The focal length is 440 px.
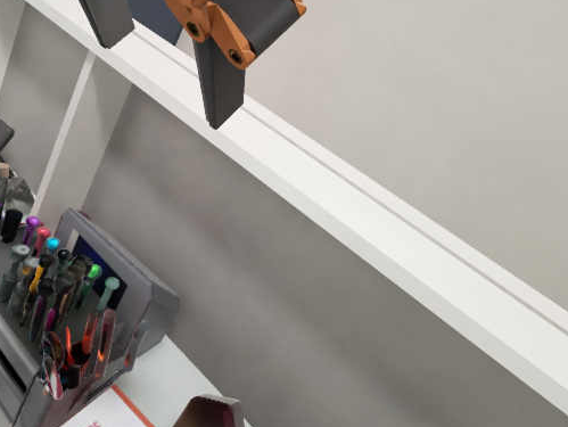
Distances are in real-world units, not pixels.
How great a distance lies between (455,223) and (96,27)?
4.042 ft

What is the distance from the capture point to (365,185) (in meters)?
0.591

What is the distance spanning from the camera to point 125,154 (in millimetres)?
641

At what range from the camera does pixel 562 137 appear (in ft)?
3.832

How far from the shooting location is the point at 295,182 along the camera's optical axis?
0.440 meters

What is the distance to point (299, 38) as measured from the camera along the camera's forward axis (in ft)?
4.515

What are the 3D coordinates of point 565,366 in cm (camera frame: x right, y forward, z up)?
(22.0, 40.8, -11.9)

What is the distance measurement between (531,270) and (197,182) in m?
1.006

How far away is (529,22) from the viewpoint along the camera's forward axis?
44.96 inches

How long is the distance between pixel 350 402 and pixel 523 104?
95.2cm

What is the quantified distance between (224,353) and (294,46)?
3.481ft

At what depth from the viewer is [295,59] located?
4.579 ft

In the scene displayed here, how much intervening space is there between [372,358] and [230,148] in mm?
287

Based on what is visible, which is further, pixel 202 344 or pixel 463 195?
pixel 463 195

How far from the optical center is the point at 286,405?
0.599 meters

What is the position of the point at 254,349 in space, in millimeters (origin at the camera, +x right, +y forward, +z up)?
(-45, 605, -174)

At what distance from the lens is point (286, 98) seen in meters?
1.433

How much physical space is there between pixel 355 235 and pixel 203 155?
26.1 centimetres

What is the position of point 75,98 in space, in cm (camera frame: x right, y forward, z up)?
(-28.3, 55.1, 15.6)
